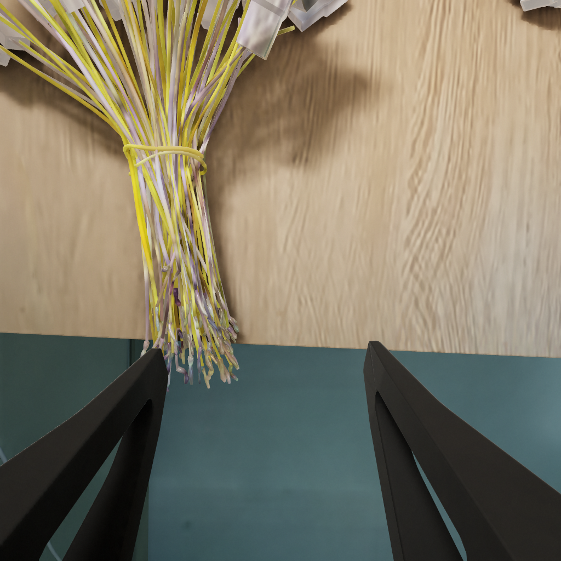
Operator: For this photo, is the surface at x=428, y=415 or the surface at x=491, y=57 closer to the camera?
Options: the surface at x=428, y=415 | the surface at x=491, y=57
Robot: the surface at x=428, y=415
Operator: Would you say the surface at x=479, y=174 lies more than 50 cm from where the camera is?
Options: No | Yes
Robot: No
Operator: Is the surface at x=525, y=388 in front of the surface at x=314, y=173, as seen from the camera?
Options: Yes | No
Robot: No
